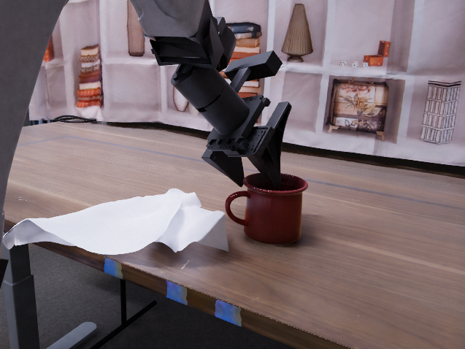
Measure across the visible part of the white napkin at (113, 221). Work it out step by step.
Physical span: about 28.7 cm
Endpoints: (15, 224), (225, 219)
Span in pixels = sqrt((225 - 15)^2 + (224 - 219)^2) = 210 px
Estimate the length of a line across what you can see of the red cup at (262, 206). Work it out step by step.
Physical span: about 10.7 cm
Endpoints: (225, 201), (301, 212)
Span in pixels = sqrt((301 - 225)^2 + (212 - 201)^2) = 77 px
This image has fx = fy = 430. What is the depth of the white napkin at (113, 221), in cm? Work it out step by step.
Distance = focal length * physical span / span in pixels = 430 * 28.7 / 210 = 58.8 cm
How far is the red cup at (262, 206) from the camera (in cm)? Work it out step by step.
Distance = focal length * physical span / span in pixels = 430 * 10.7 / 77 = 59.8 cm
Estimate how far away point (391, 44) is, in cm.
95.4
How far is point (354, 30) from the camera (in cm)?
100.2
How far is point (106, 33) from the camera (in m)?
1.333
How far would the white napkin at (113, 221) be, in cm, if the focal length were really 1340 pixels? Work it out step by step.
Distance = focal length * physical span / span in pixels = 1340 * 28.7 / 210 = 183.1 cm
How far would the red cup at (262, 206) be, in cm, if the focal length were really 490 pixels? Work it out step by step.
Distance = focal length * physical span / span in pixels = 490 * 10.7 / 77 = 68.1 cm
